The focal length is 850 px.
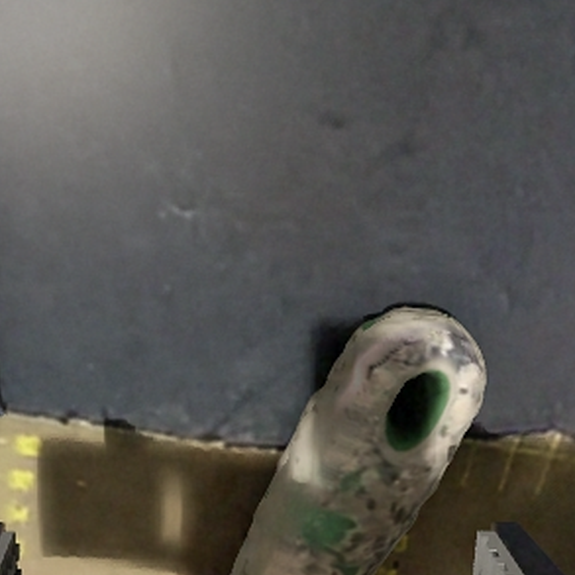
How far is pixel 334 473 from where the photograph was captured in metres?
0.21

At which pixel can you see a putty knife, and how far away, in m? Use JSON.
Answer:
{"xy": [283, 568], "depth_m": 0.221}

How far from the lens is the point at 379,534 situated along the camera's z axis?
21.8cm

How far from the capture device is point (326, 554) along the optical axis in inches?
8.61

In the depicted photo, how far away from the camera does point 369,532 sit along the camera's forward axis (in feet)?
0.71

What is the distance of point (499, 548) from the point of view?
149 millimetres

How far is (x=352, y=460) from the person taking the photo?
0.693 feet

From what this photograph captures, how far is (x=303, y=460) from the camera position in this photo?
216 mm

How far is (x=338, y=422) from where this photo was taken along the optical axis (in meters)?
0.21
